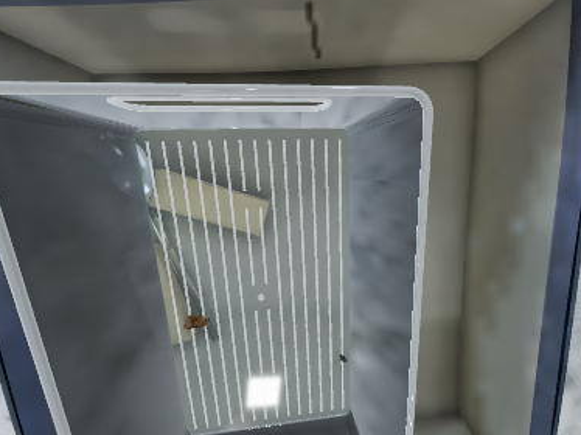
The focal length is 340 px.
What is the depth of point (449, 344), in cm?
30.0
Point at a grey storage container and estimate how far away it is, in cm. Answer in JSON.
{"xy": [322, 246], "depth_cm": 25.6}
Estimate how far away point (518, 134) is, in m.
0.202
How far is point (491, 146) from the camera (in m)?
0.231
